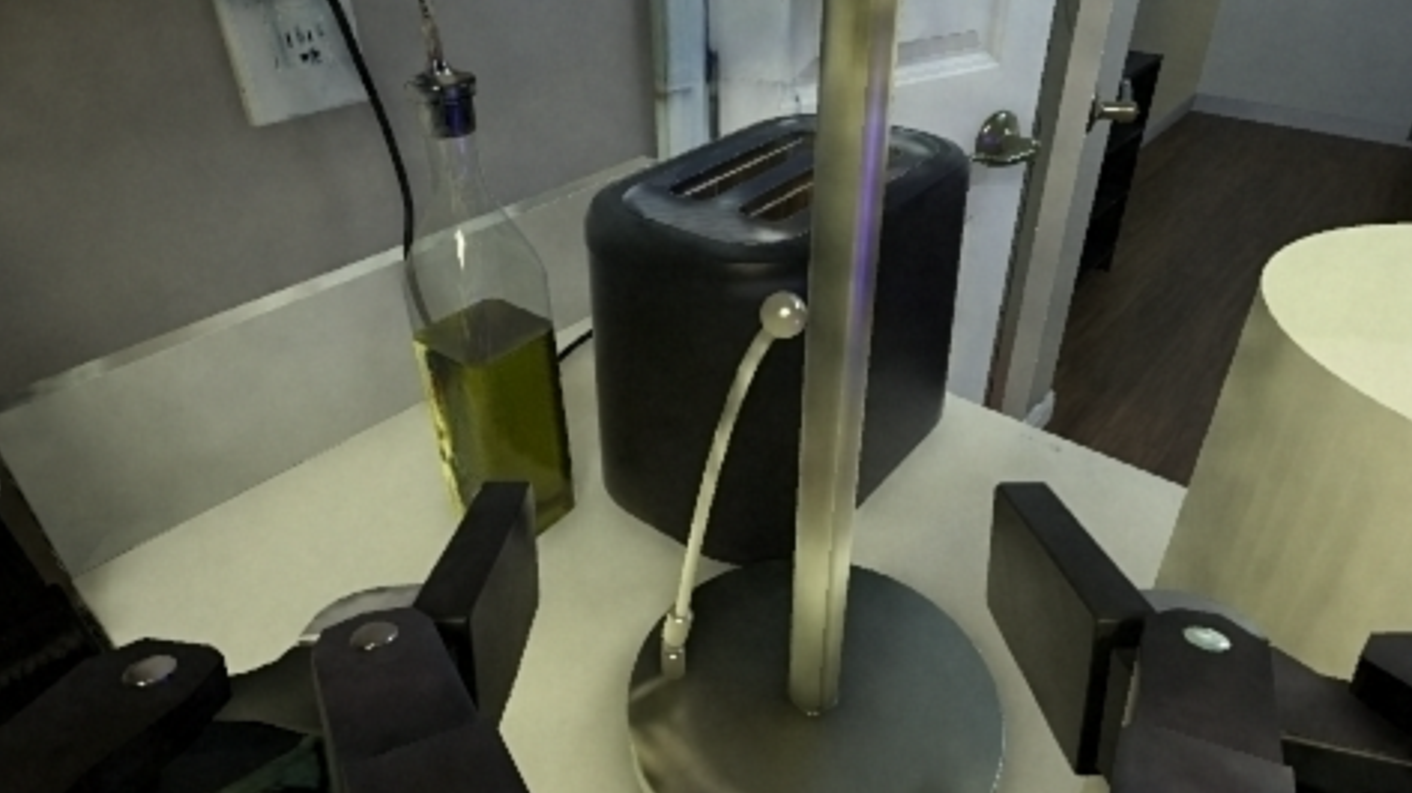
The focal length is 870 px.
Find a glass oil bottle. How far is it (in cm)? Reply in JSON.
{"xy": [483, 360], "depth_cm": 42.9}
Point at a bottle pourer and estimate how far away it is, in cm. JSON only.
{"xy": [435, 115], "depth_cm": 38.8}
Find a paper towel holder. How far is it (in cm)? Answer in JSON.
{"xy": [830, 701], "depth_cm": 38.9}
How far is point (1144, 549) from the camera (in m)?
0.494
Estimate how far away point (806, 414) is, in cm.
31.1
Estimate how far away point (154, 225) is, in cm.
49.1
